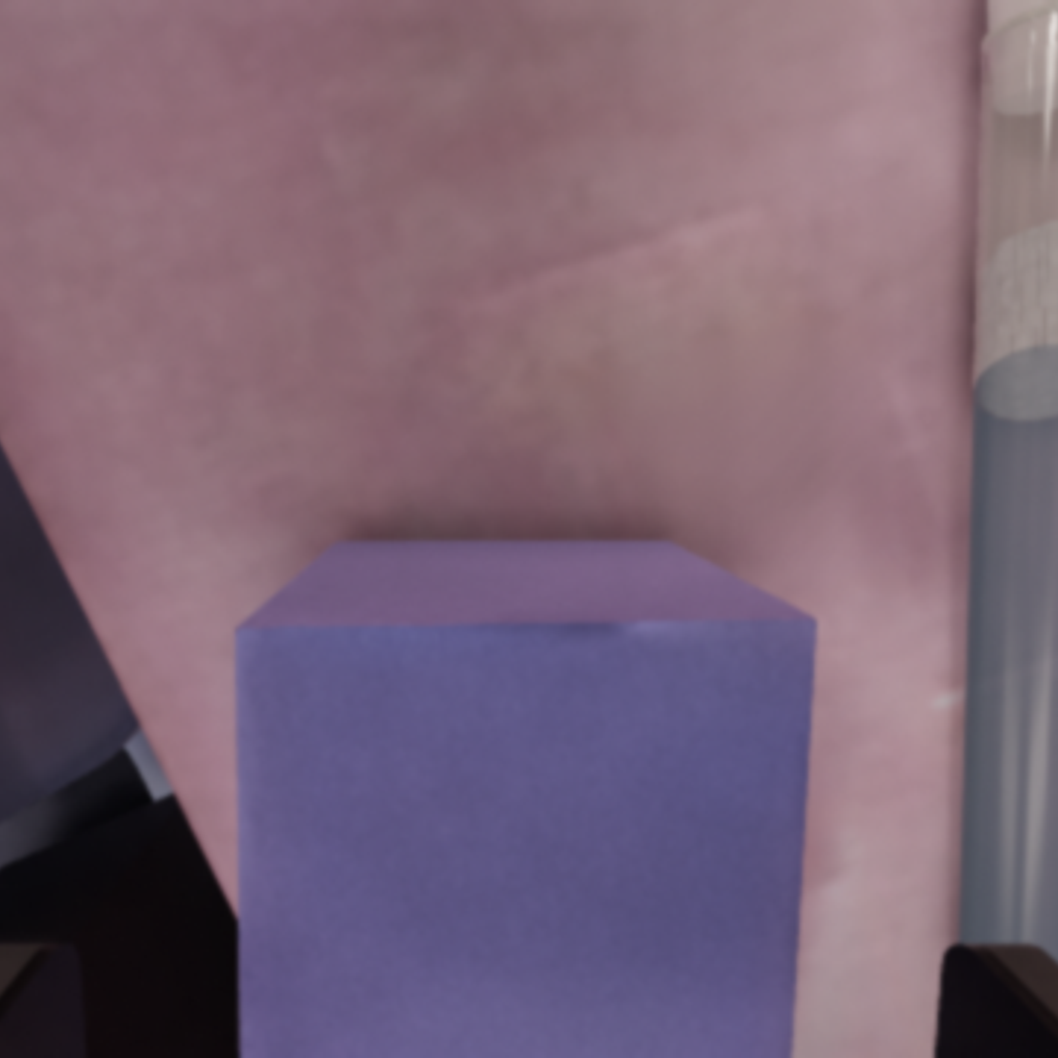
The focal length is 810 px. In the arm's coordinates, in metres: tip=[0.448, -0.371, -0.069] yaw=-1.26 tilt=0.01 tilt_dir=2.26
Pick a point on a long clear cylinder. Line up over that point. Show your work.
Long clear cylinder: pixel (1024, 806)
Spot straight below the gripper: (502, 918)
Error right in the picture: about 0.099 m
Error up in the picture: about -0.011 m (measured parallel to the ground, though from here the point appears above the landing spot)
Picture right, in the arm's axes = (cos(yaw), sin(yaw)) = (cos(-1.26), sin(-1.26)) = (0.306, -0.952)
Picture up, in the arm's axes = (-sin(yaw), cos(yaw)) = (0.952, 0.306)
Move = error right * picture right + error up * picture up = 0.099 * (0.306, -0.952) + (-0.011) * (0.952, 0.306) = (0.020, -0.098) m
Goal = tip + move = (0.448, -0.371) + (0.020, -0.098) = (0.468, -0.469) m
Distance to move = sqrt(0.020^2 + (-0.098)^2) = 0.100 m
Lined up before the move (within 0.02 m)? 0.100 >= 0.02, so no
